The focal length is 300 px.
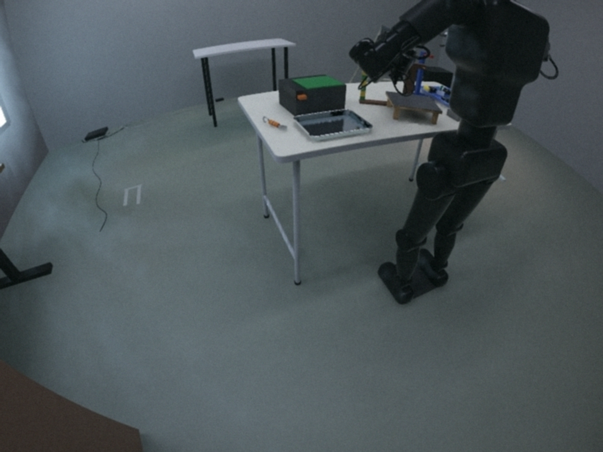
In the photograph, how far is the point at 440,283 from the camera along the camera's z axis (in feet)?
4.318

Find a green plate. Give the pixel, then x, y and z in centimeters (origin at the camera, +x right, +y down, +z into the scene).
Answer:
(305, 81), at (1.6, -55.2, 103.4)

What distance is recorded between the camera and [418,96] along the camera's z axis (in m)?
1.093

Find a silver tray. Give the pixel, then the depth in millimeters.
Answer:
[327,125], 987 millimeters

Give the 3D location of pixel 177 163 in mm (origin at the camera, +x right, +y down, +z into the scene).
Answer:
(-988, -495, 2168)

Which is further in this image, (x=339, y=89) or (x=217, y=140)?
(x=217, y=140)

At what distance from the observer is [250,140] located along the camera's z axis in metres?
2.413

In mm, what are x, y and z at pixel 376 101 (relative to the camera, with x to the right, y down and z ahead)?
(319, -530, 1154)

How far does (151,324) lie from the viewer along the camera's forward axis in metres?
1.189

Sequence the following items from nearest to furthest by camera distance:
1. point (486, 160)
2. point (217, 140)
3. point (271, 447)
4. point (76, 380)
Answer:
point (486, 160) → point (271, 447) → point (76, 380) → point (217, 140)

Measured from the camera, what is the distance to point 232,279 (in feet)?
4.558

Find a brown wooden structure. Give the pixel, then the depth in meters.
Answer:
(411,104), 1.012 meters

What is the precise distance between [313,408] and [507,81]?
49.03 inches

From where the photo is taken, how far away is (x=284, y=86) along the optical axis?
1037mm

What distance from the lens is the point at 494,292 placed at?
1.301 metres

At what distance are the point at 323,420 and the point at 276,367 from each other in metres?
0.283

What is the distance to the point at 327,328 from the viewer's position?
1208 mm

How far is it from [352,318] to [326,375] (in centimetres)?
28.9

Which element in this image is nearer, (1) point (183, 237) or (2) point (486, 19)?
(2) point (486, 19)

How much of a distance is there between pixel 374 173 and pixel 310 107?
3.734 feet
